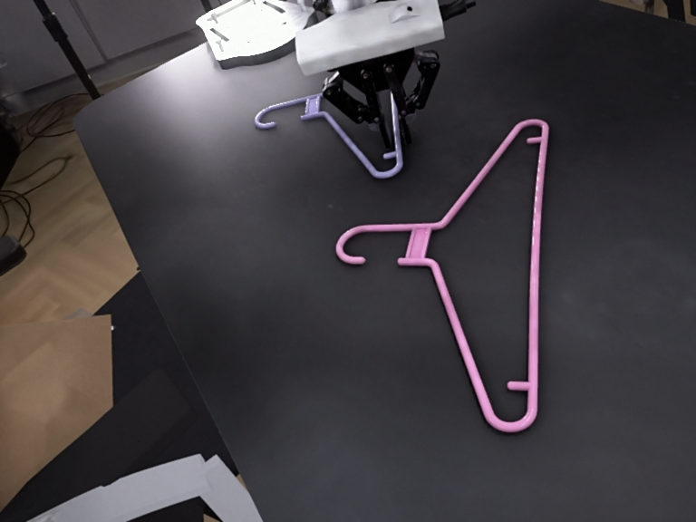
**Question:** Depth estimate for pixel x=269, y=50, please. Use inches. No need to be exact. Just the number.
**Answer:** 38

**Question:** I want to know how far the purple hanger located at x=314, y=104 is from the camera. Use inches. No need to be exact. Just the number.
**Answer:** 33

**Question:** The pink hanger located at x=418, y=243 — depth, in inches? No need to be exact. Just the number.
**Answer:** 24

